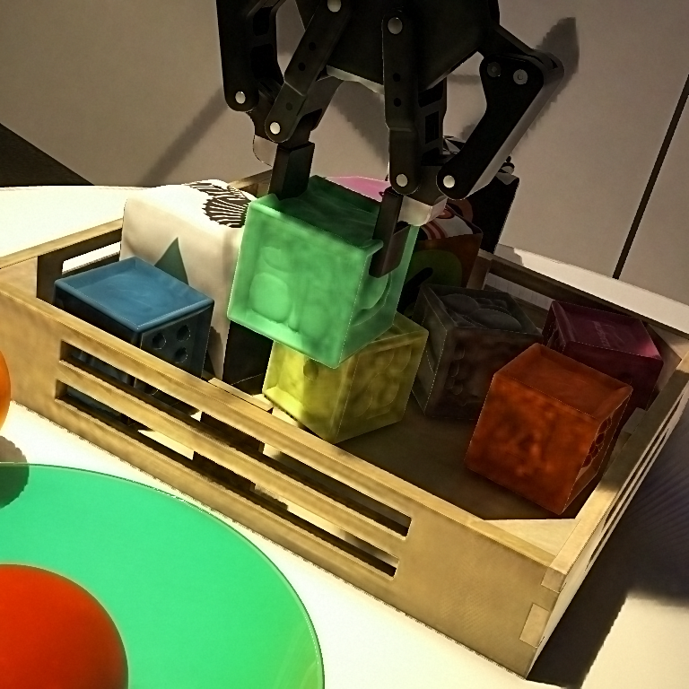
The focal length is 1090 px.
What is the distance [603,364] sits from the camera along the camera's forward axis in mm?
588

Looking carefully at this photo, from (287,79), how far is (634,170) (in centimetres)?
83.8

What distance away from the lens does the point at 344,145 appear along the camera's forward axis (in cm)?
145.6

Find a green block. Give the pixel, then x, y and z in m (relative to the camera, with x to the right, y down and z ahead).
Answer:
[312, 275], at (-0.013, -0.027, 0.435)

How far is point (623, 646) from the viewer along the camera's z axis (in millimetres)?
454

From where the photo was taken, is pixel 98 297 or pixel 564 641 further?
pixel 98 297

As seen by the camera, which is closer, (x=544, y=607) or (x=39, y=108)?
(x=544, y=607)

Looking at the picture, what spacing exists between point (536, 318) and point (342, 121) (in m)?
0.837

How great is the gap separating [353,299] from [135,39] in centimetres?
139.6

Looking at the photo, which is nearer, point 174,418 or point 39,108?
point 174,418

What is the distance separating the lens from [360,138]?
1435 mm

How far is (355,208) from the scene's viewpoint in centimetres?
46.2

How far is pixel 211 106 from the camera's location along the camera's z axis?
1617 millimetres

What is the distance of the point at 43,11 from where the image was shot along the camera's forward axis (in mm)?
1855

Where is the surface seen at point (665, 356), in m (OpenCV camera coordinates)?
(0.181, 0.007, 0.618)

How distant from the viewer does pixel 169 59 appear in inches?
65.40

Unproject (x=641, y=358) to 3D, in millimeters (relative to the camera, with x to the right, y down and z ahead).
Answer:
(158, 7, 583)

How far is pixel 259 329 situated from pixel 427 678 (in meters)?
0.153
